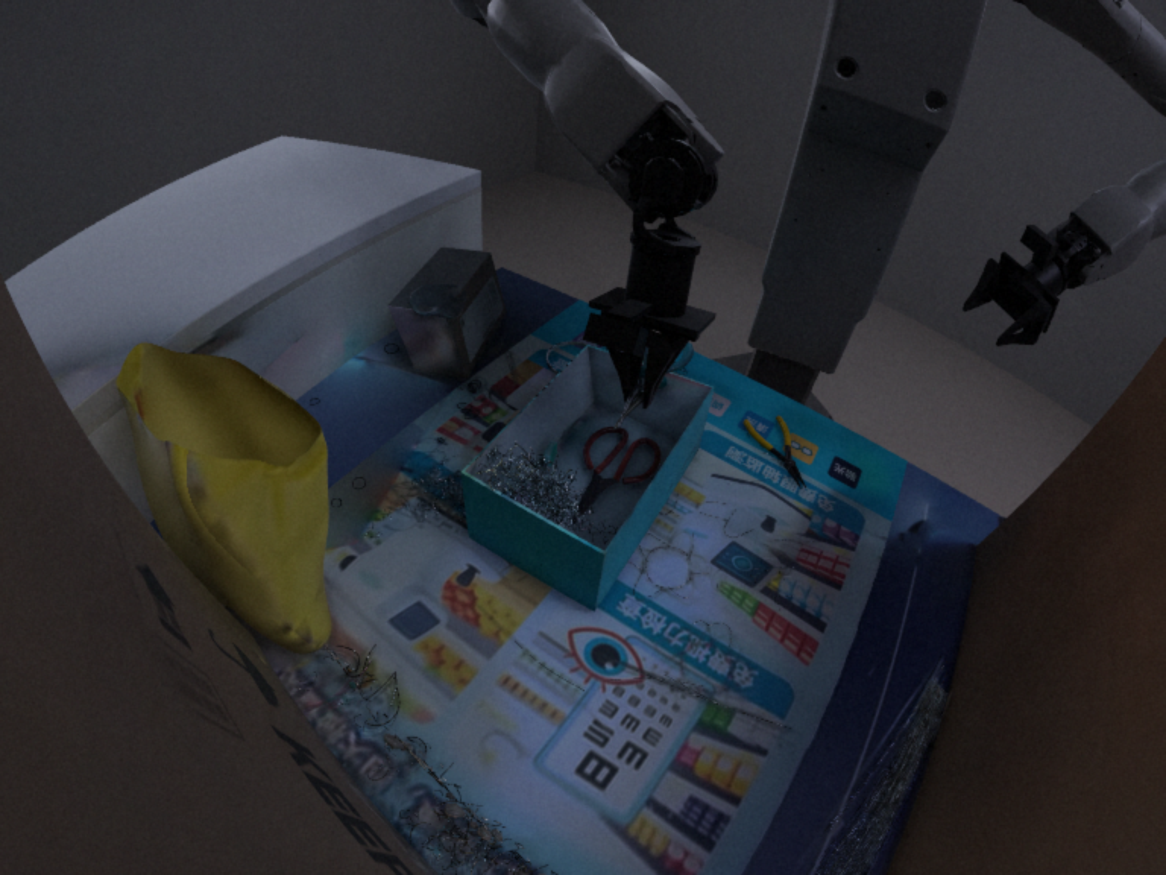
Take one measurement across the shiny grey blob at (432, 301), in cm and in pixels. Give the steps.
Actual size ≈ 7.7 cm
Opposite edges: (408, 301), (466, 301)
Size in pixels = 466 − 408 = 58 px
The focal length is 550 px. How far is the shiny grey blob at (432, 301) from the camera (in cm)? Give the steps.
Depth = focal length × actual size / size in pixels = 550 × 7.7 / 58 = 73.0 cm
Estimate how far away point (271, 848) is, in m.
0.15
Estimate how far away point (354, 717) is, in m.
0.43
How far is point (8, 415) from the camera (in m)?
0.14
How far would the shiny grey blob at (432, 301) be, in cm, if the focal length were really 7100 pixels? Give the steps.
Depth = focal length × actual size / size in pixels = 7100 × 7.7 / 58 = 942.6 cm
